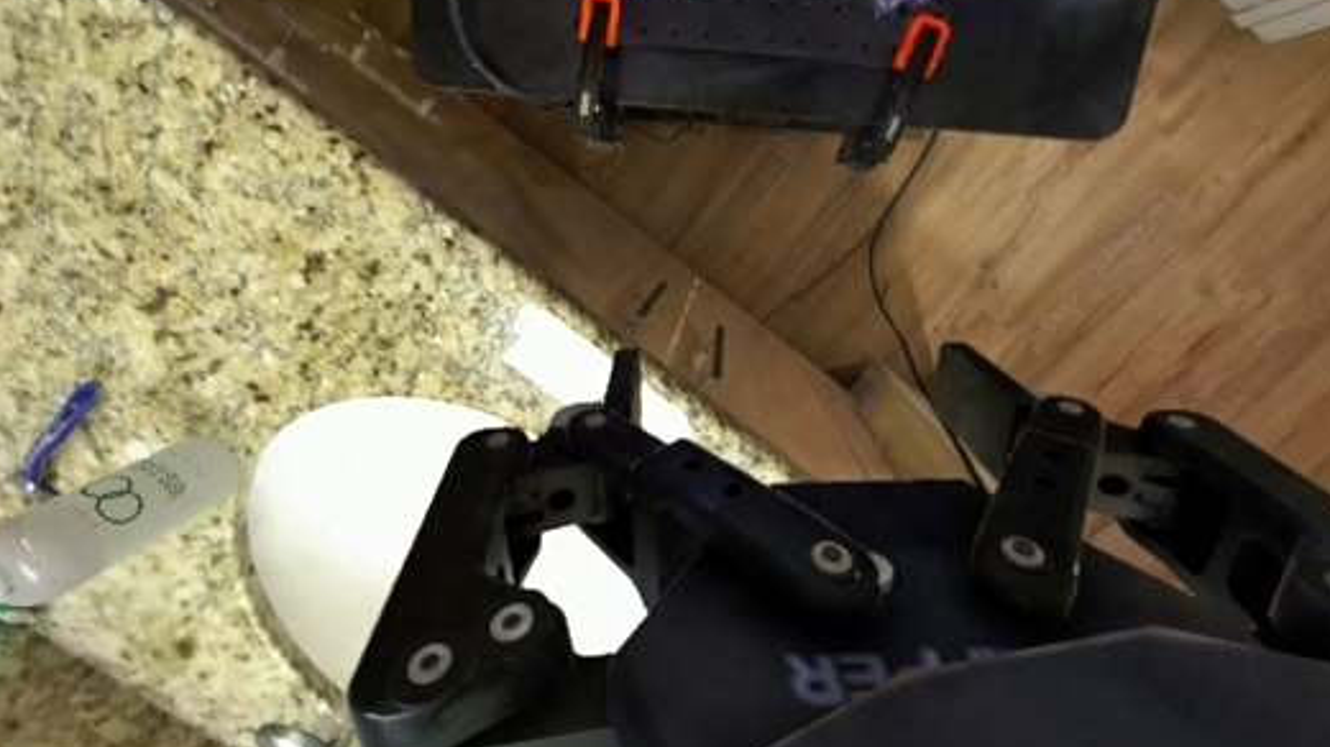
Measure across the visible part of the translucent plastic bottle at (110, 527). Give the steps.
Real span ≈ 5.4 cm
Endpoints: (88, 483), (125, 557)
Apparent span = √((125 - 88)² + (557 - 483)²) = 83 px
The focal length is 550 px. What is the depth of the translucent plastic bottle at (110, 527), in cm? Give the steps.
Depth = focal length · real span / apparent span = 550 · 5.4 / 83 = 35.8 cm
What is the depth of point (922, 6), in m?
0.425
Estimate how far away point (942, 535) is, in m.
0.084
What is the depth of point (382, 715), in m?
0.058
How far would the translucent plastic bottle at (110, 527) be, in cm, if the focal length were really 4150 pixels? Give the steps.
Depth = focal length · real span / apparent span = 4150 · 5.4 / 83 = 270.0 cm
